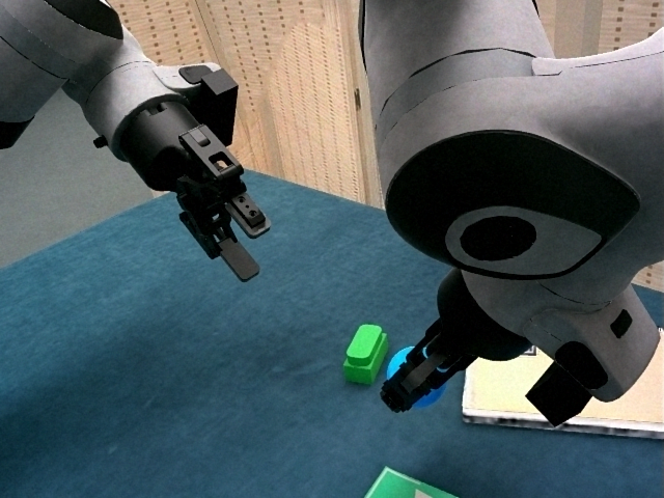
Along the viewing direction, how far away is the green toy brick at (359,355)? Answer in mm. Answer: About 676 millimeters.
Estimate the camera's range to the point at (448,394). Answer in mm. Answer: About 655 millimeters.
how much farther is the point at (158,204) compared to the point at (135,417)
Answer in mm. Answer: About 506 millimeters.
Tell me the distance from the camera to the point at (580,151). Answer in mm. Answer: About 251 millimeters.
